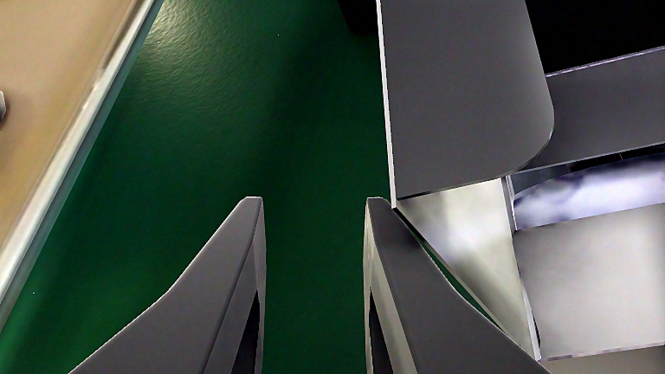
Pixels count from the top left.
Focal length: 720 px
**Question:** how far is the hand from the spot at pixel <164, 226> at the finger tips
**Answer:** About 43.6 cm

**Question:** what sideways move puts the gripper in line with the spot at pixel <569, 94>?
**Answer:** 5.5 cm right

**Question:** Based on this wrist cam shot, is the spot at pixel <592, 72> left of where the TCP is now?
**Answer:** No

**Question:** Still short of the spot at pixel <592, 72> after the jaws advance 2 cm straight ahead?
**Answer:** Yes

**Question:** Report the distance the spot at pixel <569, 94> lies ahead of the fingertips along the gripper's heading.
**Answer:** About 4.6 cm

